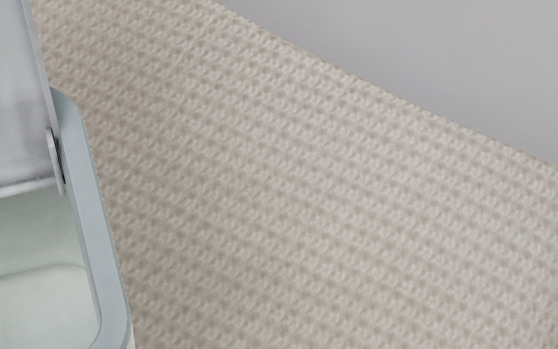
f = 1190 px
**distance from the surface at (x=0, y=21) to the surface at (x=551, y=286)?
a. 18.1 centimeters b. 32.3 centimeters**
b

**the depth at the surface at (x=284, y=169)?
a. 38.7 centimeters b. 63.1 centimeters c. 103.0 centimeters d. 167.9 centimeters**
b

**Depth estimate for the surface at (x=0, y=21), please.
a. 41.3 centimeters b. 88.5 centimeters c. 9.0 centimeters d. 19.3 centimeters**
a

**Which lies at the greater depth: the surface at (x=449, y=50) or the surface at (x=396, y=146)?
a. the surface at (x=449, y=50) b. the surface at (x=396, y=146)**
a

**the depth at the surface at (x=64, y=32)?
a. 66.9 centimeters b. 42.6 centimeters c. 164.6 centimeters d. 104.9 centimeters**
a

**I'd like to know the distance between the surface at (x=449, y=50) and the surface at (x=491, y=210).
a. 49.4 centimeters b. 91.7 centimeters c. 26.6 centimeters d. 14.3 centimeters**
b

